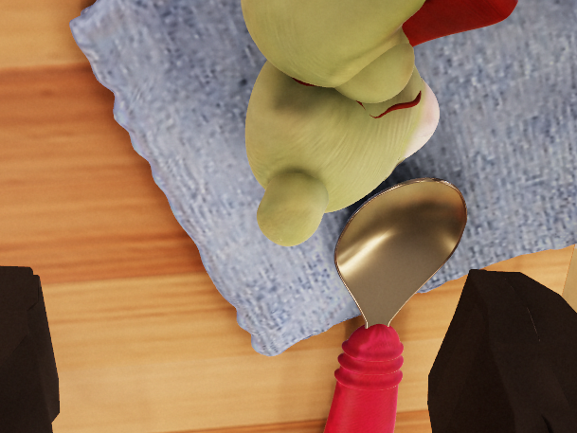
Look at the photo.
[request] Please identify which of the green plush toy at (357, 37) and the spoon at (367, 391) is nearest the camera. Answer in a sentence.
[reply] For the green plush toy at (357, 37) versus the spoon at (367, 391), closer to the camera is the green plush toy.
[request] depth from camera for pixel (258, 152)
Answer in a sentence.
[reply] As far as I can tell, pixel (258, 152) is 0.118 meters from the camera.
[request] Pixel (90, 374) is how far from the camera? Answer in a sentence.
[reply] In this image, the depth of pixel (90, 374) is roughly 0.189 meters.
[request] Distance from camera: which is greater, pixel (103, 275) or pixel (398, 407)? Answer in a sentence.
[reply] Between pixel (103, 275) and pixel (398, 407), the object deeper in the scene is pixel (398, 407).
